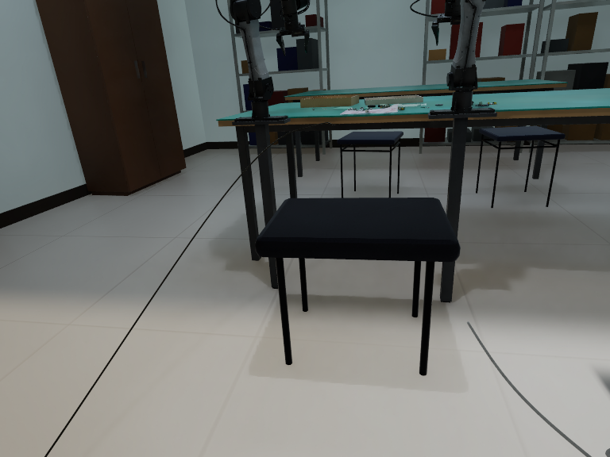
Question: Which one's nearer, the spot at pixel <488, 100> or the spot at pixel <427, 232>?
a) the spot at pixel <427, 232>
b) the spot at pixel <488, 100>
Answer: a

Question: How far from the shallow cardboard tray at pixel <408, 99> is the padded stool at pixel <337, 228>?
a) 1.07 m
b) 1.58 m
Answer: a

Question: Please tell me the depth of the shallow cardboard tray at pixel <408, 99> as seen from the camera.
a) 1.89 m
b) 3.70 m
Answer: a

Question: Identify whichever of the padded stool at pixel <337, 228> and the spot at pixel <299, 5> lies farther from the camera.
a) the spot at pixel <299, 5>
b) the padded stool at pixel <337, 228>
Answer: a

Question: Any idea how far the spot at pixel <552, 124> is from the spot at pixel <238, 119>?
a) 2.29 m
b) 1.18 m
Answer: b

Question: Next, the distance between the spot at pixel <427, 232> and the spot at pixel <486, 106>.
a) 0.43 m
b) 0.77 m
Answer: b

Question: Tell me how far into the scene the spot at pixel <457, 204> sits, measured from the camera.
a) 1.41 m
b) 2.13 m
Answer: a

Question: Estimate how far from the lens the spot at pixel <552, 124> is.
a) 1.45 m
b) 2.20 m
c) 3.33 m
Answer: a

